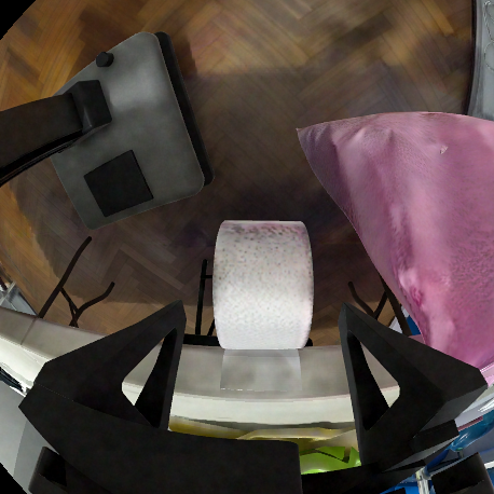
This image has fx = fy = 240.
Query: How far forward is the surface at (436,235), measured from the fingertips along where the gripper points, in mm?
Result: 45 mm.
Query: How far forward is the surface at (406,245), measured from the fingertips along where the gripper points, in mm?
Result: 53 mm.
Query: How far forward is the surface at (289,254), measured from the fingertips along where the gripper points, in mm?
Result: 15 mm.
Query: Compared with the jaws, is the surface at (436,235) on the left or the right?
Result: Right.
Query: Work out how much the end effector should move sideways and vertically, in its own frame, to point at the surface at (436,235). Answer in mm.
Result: Right 127 mm, up 22 mm.
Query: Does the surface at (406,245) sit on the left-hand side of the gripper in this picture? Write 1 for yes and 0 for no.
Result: 0
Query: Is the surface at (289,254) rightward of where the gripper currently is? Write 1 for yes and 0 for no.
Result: 1
